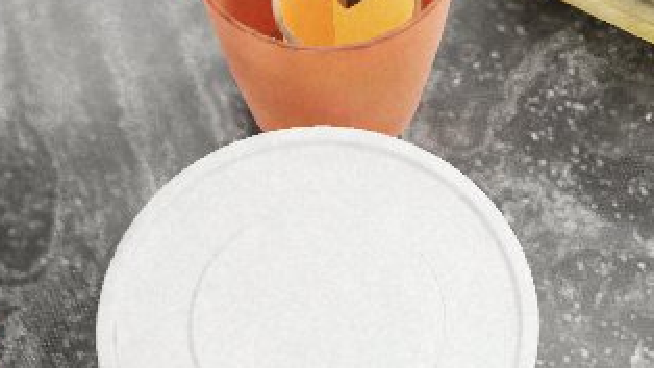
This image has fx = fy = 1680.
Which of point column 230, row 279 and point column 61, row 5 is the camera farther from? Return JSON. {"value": "point column 61, row 5"}
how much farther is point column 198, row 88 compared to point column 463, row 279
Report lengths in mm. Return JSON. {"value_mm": 222}
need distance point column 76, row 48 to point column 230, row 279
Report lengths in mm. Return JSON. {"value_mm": 245}
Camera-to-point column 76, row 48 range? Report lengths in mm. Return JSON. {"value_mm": 532}
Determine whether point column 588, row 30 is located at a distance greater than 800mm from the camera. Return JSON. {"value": false}
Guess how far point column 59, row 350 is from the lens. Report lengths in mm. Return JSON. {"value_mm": 485}
